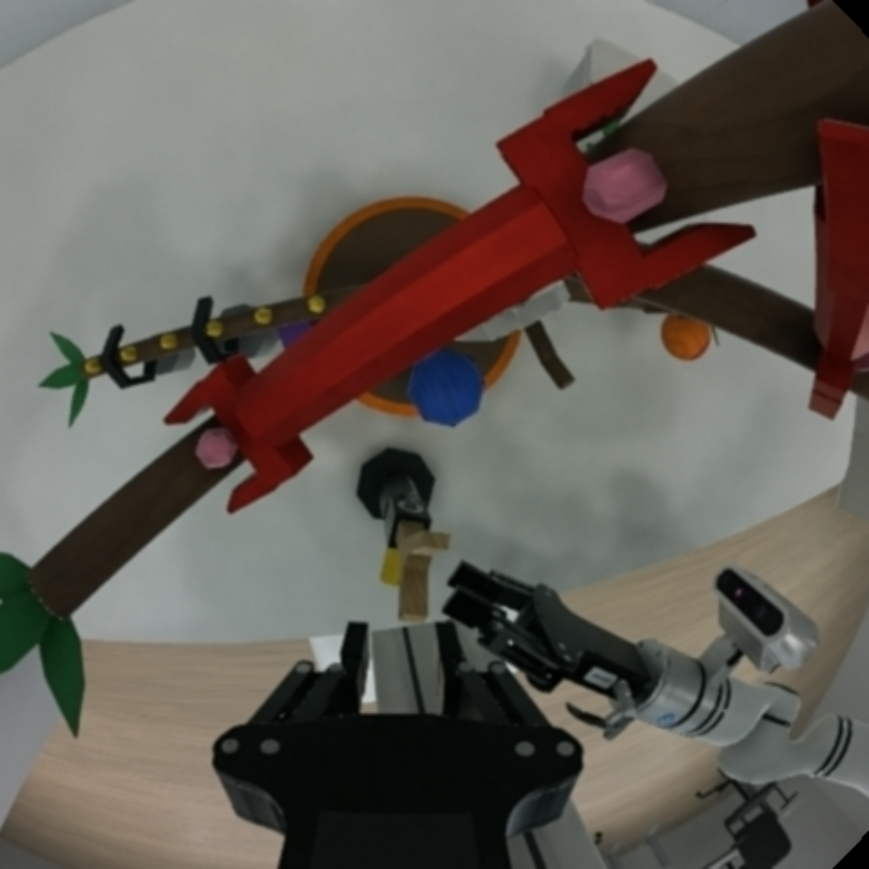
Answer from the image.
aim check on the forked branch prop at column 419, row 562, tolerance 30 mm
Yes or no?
Yes

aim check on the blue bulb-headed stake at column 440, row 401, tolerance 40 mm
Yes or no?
No

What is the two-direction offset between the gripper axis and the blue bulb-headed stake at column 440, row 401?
Right: 16 mm, up: 86 mm

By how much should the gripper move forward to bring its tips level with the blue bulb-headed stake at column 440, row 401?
49 mm

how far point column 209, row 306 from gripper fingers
147 mm

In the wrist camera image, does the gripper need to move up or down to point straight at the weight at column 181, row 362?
Up

